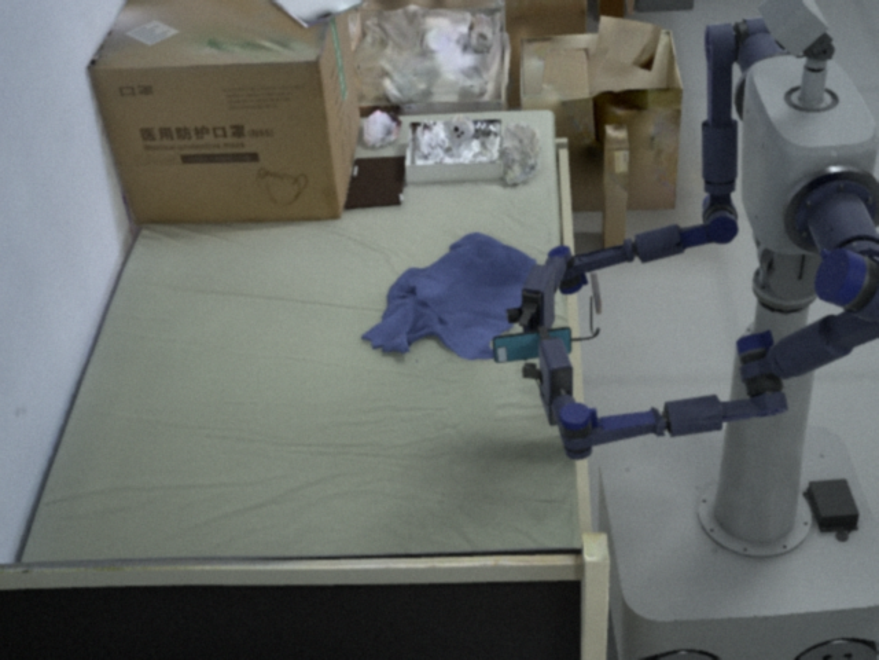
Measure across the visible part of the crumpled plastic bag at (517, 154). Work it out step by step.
True span ~ 11.7 cm
Edges: (499, 154), (539, 154)
Span in pixels = 539 - 499 = 40 px
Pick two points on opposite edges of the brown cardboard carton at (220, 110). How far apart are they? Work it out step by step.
True span ~ 76.6 cm
Edges: (101, 114), (358, 106)
Span in pixels = sqrt((358 - 101)**2 + (114 - 106)**2) = 257 px
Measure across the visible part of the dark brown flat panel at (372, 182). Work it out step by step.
True span ~ 15.5 cm
Edges: (350, 182), (403, 182)
Span in pixels = 403 - 350 = 53 px
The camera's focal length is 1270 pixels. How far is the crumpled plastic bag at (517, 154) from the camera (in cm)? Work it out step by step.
Distance = focal length * true span / span in pixels = 1270 * 11.7 / 40 = 371.5 cm
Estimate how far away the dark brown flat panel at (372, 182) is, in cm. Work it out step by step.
Distance = focal length * true span / span in pixels = 1270 * 15.5 / 53 = 371.4 cm
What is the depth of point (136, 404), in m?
3.040
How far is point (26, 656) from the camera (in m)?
2.412
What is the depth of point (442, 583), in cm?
225.2
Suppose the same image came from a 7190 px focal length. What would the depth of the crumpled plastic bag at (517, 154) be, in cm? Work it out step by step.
Distance = focal length * true span / span in pixels = 7190 * 11.7 / 40 = 2103.1 cm
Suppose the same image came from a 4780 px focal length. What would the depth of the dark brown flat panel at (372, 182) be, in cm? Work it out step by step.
Distance = focal length * true span / span in pixels = 4780 * 15.5 / 53 = 1397.9 cm
